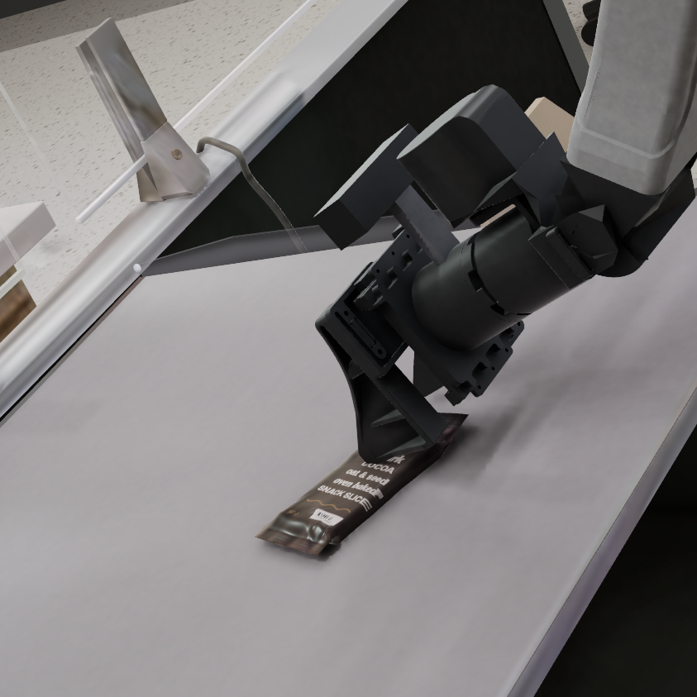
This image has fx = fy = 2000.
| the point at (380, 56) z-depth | 2.09 m |
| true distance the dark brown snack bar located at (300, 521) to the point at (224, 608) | 0.07 m |
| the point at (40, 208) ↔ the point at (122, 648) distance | 1.10 m |
